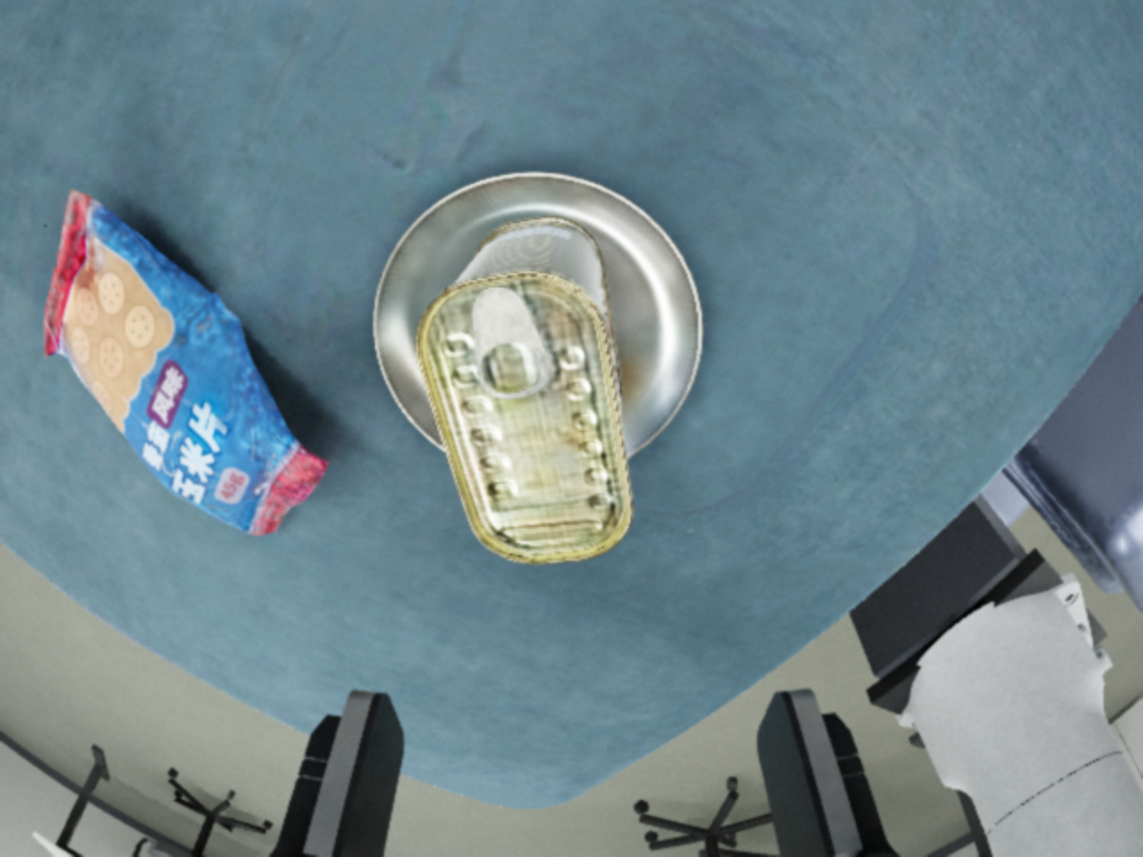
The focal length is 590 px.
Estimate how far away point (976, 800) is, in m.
0.273
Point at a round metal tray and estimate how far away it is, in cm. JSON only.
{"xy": [656, 350], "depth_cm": 25.2}
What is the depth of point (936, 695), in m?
0.336
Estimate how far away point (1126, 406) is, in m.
0.319
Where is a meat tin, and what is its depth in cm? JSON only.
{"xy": [534, 384], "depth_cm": 16.3}
